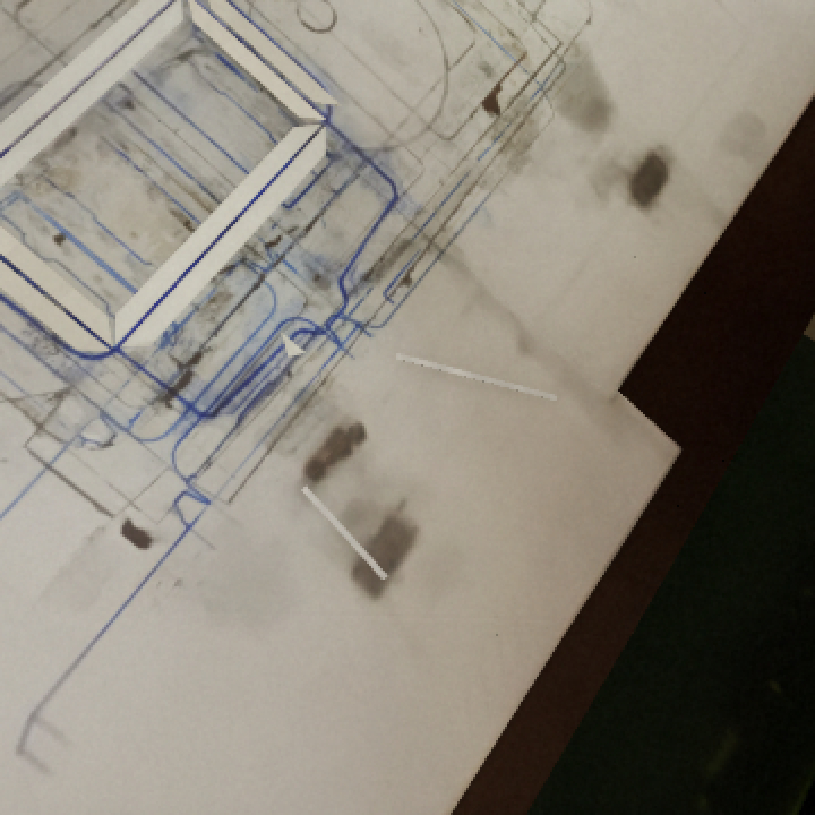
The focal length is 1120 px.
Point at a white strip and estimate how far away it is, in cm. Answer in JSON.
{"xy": [252, 59], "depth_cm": 54.7}
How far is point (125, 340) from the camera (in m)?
0.491
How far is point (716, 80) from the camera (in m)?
0.667
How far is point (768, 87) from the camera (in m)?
0.683
